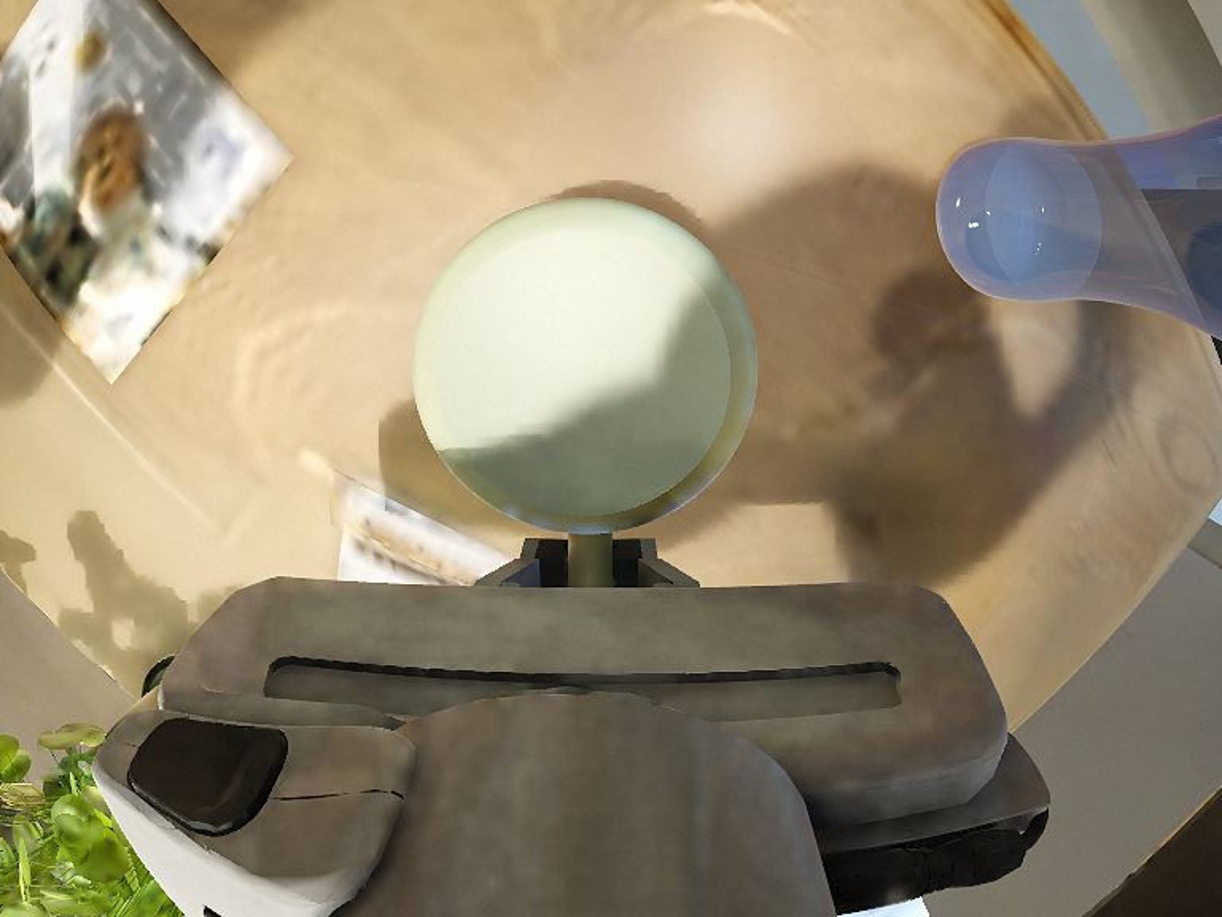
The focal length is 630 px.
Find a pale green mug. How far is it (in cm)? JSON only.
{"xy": [578, 429], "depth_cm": 17.8}
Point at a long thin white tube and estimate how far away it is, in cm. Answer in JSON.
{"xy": [438, 542], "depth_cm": 28.0}
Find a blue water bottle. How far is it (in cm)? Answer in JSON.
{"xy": [1062, 223], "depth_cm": 16.1}
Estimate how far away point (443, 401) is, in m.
0.175
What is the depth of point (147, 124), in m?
0.213
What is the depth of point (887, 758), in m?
0.103
